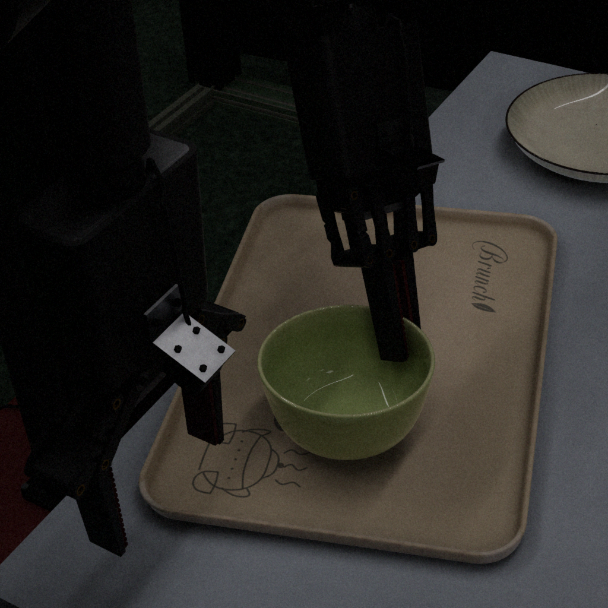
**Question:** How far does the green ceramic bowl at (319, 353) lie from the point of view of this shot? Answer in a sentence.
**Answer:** The green ceramic bowl at (319, 353) sits about 86.9 centimeters away.

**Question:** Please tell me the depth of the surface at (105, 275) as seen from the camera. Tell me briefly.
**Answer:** 53.9 centimeters, roughly.

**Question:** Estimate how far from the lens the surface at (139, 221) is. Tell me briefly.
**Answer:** About 54.8 centimeters from the camera.

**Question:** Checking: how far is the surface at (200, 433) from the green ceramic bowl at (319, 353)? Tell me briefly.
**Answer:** ~17.5 centimeters

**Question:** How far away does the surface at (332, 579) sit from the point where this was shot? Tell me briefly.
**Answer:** 76.1 centimeters.

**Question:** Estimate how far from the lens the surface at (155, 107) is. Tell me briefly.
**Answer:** About 243.3 centimeters.

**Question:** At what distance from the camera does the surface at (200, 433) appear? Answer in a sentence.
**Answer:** I'd estimate 71.6 centimeters.

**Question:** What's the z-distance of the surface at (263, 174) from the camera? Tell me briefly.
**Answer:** About 222.3 centimeters from the camera.

